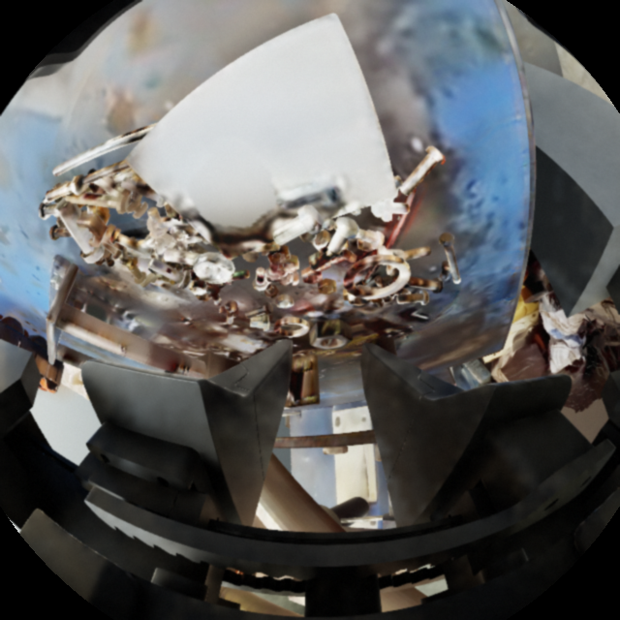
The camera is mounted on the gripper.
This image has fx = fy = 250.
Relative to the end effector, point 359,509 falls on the right.
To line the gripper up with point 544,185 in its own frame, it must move 0.106 m up.
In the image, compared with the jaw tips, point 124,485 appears lower.
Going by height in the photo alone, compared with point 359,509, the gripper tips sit higher.
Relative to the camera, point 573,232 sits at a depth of 0.104 m.
